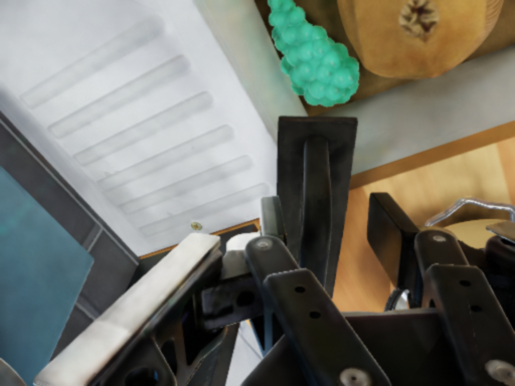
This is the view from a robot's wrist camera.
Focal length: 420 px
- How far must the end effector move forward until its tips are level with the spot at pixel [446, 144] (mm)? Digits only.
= 35
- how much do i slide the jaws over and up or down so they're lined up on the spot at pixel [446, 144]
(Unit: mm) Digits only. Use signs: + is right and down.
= 63, -18
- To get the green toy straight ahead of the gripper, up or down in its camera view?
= up
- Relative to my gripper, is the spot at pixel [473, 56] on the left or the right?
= right
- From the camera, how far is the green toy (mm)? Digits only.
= 238
